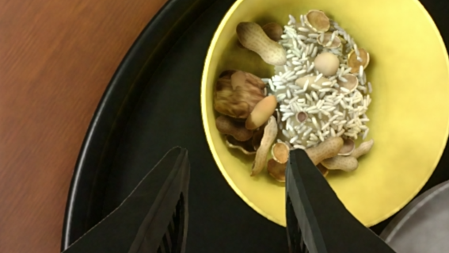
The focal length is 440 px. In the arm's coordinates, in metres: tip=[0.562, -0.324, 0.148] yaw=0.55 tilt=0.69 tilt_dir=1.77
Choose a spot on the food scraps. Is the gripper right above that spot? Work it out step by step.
Food scraps: at (321, 94)
Where the gripper would land: (191, 134)
Gap right in the image ≈ 0.064 m
Gap up in the image ≈ 0.020 m
Image right, in the arm's axes = (cos(yaw), sin(yaw)) = (cos(0.55), sin(0.55)) = (0.853, 0.523)
Image up, in the arm's axes = (-sin(yaw), cos(yaw)) = (-0.523, 0.853)
Move = gap right × image right + gap up × image up = 0.064 × (0.853, 0.523) + 0.020 × (-0.523, 0.853) = (0.044, 0.051) m
Target = tip + move = (0.562, -0.324) + (0.044, 0.051) = (0.606, -0.273) m
Length of the move = √(0.044² + 0.051²) = 0.067 m
Lined up (within 0.02 m)? 0.067 ≥ 0.02, so no
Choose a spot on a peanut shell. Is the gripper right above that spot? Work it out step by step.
Peanut shell: at (272, 123)
Where the gripper would land: (191, 134)
Gap right in the image ≈ 0.034 m
Gap up in the image ≈ 0.006 m
Image right, in the arm's axes = (cos(yaw), sin(yaw)) = (cos(0.55), sin(0.55)) = (0.853, 0.523)
Image up, in the arm's axes = (-sin(yaw), cos(yaw)) = (-0.523, 0.853)
Move = gap right × image right + gap up × image up = 0.034 × (0.853, 0.523) + 0.006 × (-0.523, 0.853) = (0.026, 0.023) m
Target = tip + move = (0.562, -0.324) + (0.026, 0.023) = (0.588, -0.301) m
Length of the move = √(0.026² + 0.023²) = 0.035 m
Lined up (within 0.02 m)? 0.035 ≥ 0.02, so no
